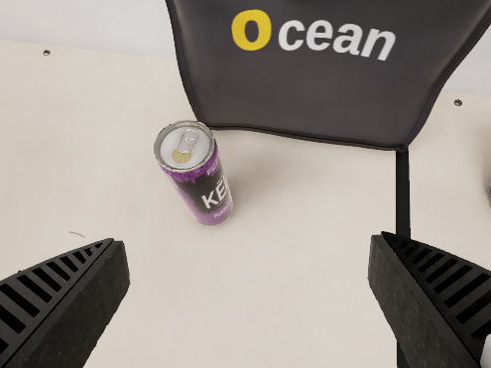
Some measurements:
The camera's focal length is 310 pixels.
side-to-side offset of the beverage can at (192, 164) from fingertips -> Laterally, the beverage can at (192, 164) lies away from the gripper tips by 56 mm to the left.
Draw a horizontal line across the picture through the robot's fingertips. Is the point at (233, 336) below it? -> Yes.
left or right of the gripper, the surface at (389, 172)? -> Relative to the gripper, the surface at (389, 172) is on the right.
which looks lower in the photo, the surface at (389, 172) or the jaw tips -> The jaw tips are lower in the photo.
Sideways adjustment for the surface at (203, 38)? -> The side offset from the fingertips to the surface at (203, 38) works out to 48 mm to the left.
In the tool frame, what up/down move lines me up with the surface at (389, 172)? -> For the arm to point straight at the surface at (389, 172), its up/down shift in gripper coordinates is 56 mm down.
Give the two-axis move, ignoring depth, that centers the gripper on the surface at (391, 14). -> To center the surface at (391, 14) on the tool axis, the gripper moves 108 mm to the right and 117 mm up.
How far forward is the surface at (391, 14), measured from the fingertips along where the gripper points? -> Only counting the approach direction, the surface at (391, 14) is forward of the fingertip plane by 170 mm.
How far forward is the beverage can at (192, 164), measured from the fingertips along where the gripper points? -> Projected onto the approach axis, the distance from the fingertips to the beverage can at (192, 164) comes to 155 mm.
